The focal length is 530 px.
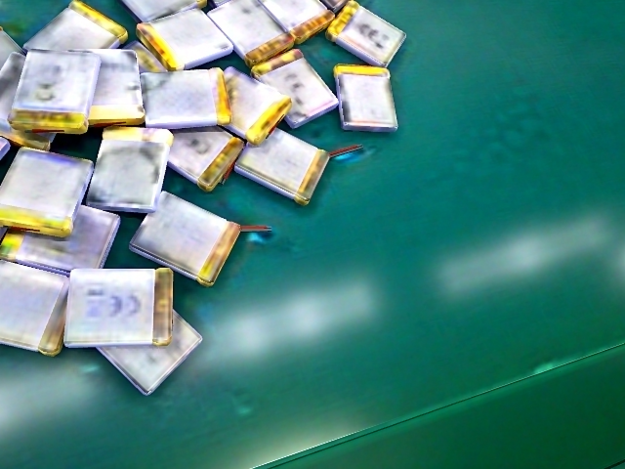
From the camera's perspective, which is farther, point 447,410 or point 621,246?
point 621,246

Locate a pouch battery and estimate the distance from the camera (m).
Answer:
[359, 99], 0.181 m

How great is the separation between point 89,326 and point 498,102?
16.1 cm

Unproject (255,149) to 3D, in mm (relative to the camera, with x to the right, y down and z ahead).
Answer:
(-18, -26, 164)

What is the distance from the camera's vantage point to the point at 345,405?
14.5 centimetres

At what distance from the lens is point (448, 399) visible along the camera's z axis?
0.153m

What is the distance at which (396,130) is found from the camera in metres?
0.185

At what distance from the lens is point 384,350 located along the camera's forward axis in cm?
15.4

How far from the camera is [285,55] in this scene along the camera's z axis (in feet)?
0.592

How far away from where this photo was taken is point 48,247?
0.139 m

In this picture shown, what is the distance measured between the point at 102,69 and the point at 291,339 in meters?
0.095

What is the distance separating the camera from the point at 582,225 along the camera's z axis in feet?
0.618

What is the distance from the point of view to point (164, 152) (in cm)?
15.0

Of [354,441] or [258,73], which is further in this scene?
[258,73]

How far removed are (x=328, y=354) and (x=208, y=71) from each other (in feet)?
0.303

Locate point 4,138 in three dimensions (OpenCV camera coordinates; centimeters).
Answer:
(-8.4, -2.6, 14.6)

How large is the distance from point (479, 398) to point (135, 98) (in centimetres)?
13.3

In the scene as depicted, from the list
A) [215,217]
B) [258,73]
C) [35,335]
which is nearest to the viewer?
[35,335]
